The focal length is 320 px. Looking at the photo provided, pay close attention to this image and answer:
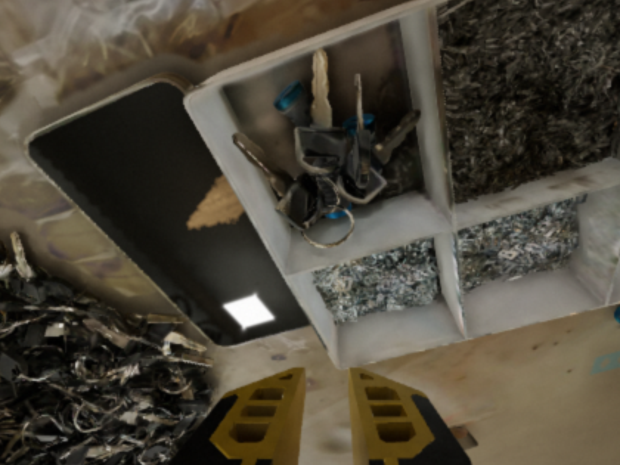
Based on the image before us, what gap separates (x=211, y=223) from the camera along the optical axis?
18.1 cm

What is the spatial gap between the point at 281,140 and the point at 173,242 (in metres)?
0.09

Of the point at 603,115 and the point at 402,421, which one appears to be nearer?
the point at 402,421

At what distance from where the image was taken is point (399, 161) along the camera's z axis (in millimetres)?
167

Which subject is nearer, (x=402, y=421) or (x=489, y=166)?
(x=402, y=421)

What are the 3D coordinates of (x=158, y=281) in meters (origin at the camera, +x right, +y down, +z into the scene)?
(-0.092, 0.030, 0.208)

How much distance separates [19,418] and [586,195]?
39.3 centimetres

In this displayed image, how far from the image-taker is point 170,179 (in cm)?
16.7

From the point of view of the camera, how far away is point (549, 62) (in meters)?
0.12

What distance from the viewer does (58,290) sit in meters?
0.22

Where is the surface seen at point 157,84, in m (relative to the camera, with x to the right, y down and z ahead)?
(-0.063, -0.062, 0.141)

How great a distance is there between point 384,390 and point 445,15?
0.14m

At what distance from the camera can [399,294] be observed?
215 mm

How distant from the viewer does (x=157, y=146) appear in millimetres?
157

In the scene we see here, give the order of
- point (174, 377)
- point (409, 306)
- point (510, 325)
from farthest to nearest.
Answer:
point (174, 377), point (409, 306), point (510, 325)

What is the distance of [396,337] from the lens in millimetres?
208

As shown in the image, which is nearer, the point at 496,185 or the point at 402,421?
the point at 402,421

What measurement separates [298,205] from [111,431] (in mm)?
264

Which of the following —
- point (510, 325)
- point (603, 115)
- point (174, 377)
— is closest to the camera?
point (603, 115)

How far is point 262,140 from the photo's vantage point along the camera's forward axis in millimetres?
161

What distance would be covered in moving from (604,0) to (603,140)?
0.06m

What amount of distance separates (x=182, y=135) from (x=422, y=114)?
0.11 m

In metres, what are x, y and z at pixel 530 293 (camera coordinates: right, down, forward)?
(0.143, 0.039, 0.197)
